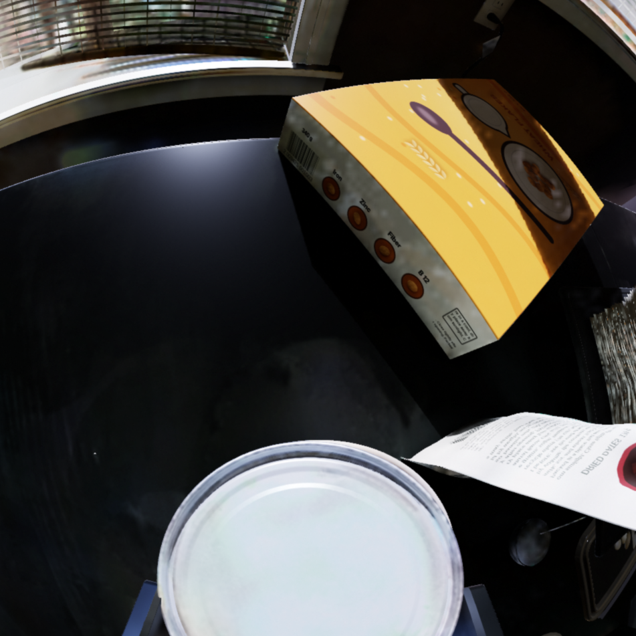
In this photo, of the dark grey disc located at (x=530, y=550) and point (x=298, y=541), the more distant one is the dark grey disc located at (x=530, y=550).
Of point (x=297, y=156) and the short can located at (x=350, y=535), the camera is closer to the short can located at (x=350, y=535).
Measured in 3D, the distance from the dark grey disc located at (x=530, y=550) to the short can located at (x=350, y=535) is 17.0 centimeters.
Of the yellow-orange box located at (x=440, y=148) and point (x=8, y=521), the more remote from the camera is the yellow-orange box located at (x=440, y=148).
Point (x=99, y=352) has a depth from the camera of 16.0 centimeters.
From the viewpoint of this photo, point (x=271, y=527) is 7.9 centimeters away.
From the camera's viewpoint, the farther of point (x=92, y=469) and point (x=632, y=398) is point (x=632, y=398).
